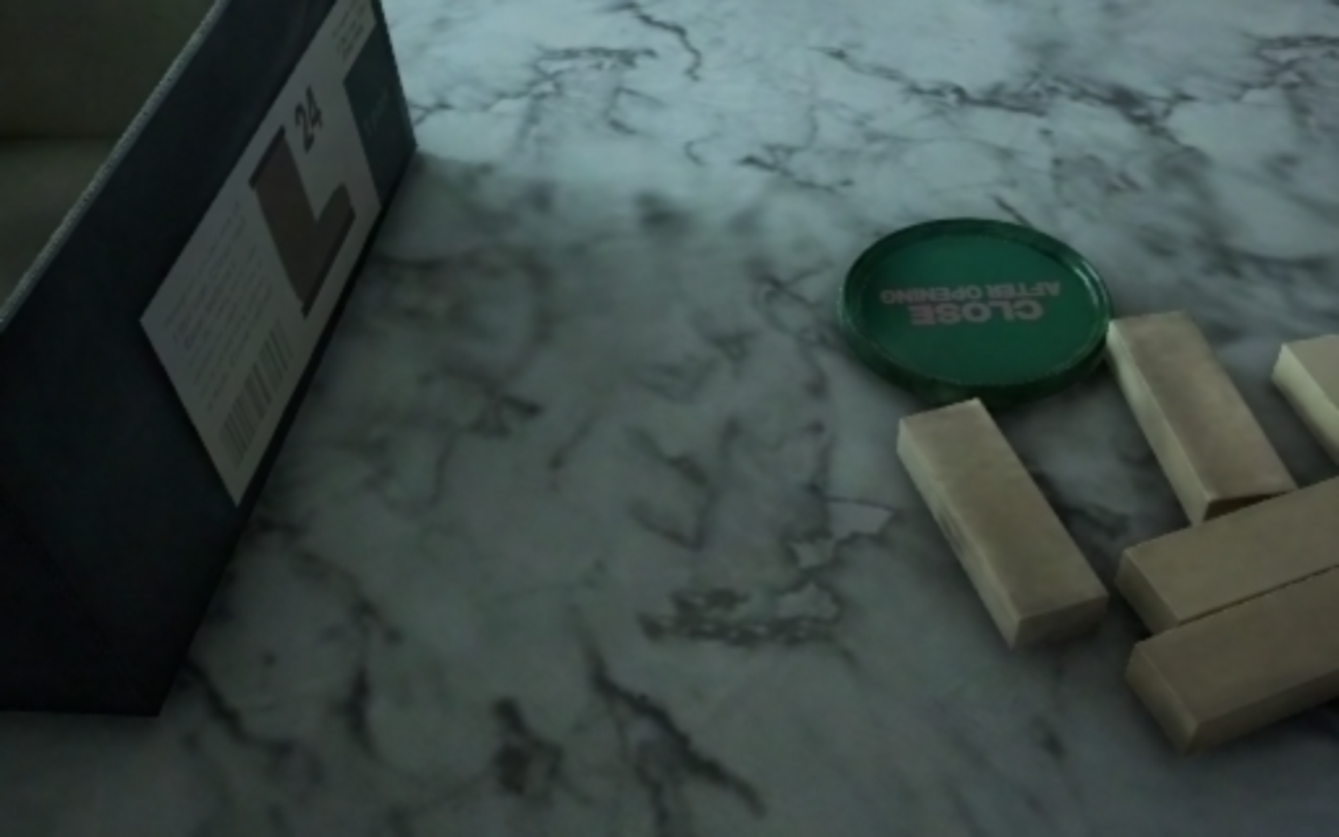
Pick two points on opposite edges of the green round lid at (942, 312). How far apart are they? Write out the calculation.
Physical size ≈ 8.6 cm
Edge pixels: (840, 312), (1113, 312)
Size in pixels = 1113 − 840 = 273 px
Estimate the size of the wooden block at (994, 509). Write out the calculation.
Physical size ≈ 7.6 cm
Edge pixels: (936, 409), (1069, 638)
Size in pixels = √((1069 − 936)² + (638 − 409)²) = 265 px
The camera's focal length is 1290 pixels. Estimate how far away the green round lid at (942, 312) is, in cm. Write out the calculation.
Distance = focal length × physical size / size in pixels = 1290 × 8.6 / 273 = 40.6 cm
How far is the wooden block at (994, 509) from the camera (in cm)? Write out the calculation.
Distance = focal length × physical size / size in pixels = 1290 × 7.6 / 265 = 37.0 cm
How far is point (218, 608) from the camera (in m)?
0.357
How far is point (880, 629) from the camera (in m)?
0.338
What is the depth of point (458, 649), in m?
0.342
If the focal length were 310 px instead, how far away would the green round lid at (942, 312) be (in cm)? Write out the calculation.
Distance = focal length × physical size / size in pixels = 310 × 8.6 / 273 = 9.8 cm
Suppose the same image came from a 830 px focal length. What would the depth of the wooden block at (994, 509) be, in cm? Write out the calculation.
Distance = focal length × physical size / size in pixels = 830 × 7.6 / 265 = 23.8 cm
